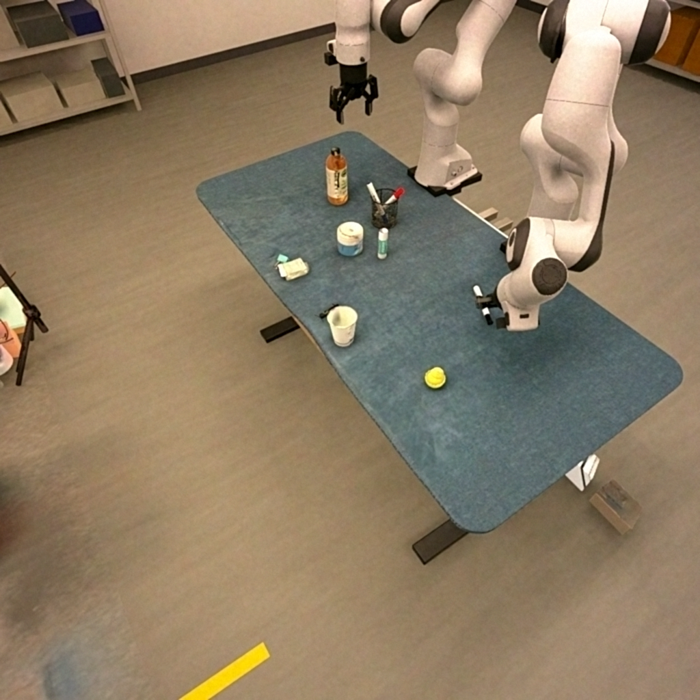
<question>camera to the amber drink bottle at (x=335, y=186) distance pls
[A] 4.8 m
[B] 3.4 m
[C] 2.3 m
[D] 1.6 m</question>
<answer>D</answer>
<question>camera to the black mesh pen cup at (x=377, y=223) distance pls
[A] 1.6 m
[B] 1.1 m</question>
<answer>A</answer>
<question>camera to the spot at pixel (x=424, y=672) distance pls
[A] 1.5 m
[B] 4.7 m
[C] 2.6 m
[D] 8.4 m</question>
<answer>A</answer>
